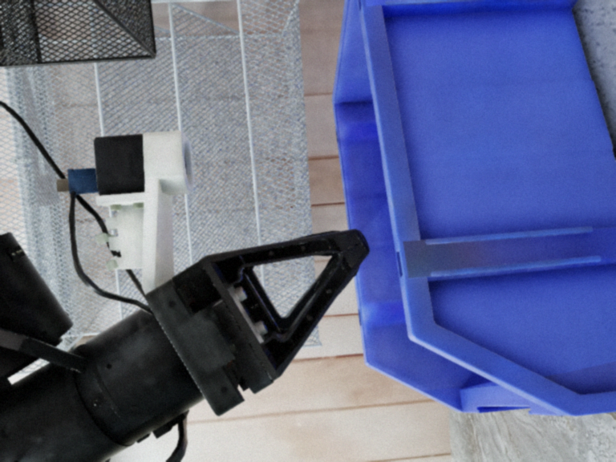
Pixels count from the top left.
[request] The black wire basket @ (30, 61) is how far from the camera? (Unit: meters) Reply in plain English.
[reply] The black wire basket @ (30, 61) appears at a camera distance of 0.442 m.
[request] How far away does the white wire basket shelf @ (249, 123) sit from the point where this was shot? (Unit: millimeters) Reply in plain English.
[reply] The z-distance from the camera to the white wire basket shelf @ (249, 123) is 475 mm.
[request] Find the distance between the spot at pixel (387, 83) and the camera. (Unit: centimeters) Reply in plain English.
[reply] Looking through the camera, the spot at pixel (387, 83) is about 24.8 cm away.
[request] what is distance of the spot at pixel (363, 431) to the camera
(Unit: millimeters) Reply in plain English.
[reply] From the lens, the spot at pixel (363, 431) is about 672 mm away.
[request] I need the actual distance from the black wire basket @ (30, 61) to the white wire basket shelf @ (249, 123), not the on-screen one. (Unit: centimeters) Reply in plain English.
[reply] Measured in 3D, the distance from the black wire basket @ (30, 61) to the white wire basket shelf @ (249, 123) is 18.4 cm.
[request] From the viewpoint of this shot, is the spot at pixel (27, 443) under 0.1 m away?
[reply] No.
